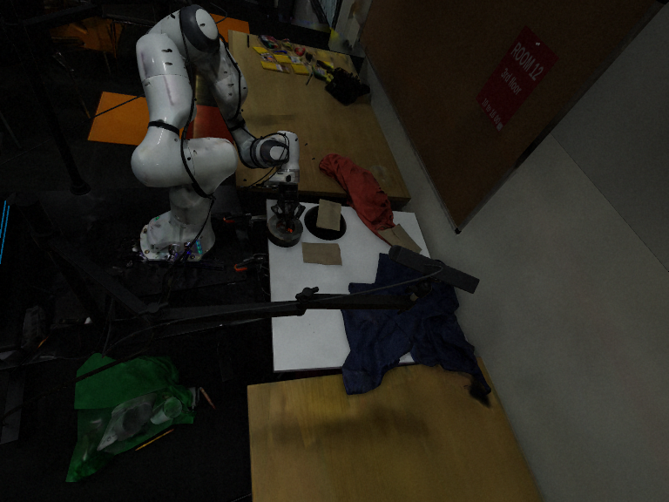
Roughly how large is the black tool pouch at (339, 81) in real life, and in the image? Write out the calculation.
Physical size ≈ 23.5 cm
Edge pixels: (328, 72), (358, 96)
Apparent size = sqrt((358 - 328)^2 + (96 - 72)^2) = 38 px
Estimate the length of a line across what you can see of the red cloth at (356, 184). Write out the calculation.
Physical size ≈ 48.5 cm
Edge pixels: (331, 153), (391, 228)
Apparent size = sqrt((391 - 331)^2 + (228 - 153)^2) = 96 px
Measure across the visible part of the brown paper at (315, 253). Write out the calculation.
Physical size ≈ 16.6 cm
Edge pixels: (302, 253), (340, 254)
Apparent size = sqrt((340 - 302)^2 + (254 - 253)^2) = 38 px
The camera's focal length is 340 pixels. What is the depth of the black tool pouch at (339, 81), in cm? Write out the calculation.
Distance from the camera = focal length * physical size / apparent size = 340 * 23.5 / 38 = 210.3 cm
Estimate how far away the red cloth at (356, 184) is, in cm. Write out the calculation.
Distance from the camera = focal length * physical size / apparent size = 340 * 48.5 / 96 = 171.8 cm
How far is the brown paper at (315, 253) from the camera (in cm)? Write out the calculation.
Distance from the camera = focal length * physical size / apparent size = 340 * 16.6 / 38 = 148.5 cm
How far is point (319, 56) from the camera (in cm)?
247.6
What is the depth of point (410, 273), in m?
1.50
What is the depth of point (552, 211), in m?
1.07
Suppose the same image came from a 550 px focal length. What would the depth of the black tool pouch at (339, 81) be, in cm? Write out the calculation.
Distance from the camera = focal length * physical size / apparent size = 550 * 23.5 / 38 = 340.1 cm
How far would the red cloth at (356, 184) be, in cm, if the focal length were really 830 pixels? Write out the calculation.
Distance from the camera = focal length * physical size / apparent size = 830 * 48.5 / 96 = 419.3 cm
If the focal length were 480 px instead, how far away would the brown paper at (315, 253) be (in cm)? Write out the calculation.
Distance from the camera = focal length * physical size / apparent size = 480 * 16.6 / 38 = 209.7 cm
